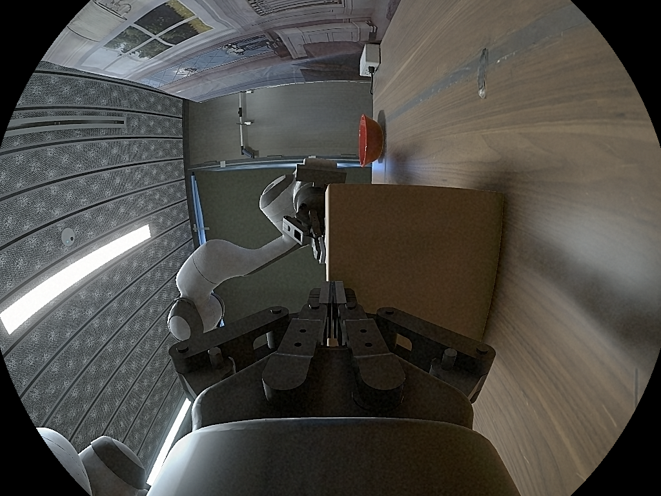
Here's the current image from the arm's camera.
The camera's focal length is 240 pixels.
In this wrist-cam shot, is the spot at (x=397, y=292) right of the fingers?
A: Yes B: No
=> A
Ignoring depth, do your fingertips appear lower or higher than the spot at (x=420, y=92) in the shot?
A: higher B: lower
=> B
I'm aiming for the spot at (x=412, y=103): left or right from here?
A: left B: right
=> B
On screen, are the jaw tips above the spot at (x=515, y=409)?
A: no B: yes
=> B
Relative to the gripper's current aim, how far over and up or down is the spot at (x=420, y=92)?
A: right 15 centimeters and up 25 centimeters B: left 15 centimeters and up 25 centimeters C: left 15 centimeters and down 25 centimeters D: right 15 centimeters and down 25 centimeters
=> A
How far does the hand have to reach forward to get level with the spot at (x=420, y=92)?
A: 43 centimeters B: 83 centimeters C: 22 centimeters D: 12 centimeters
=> C
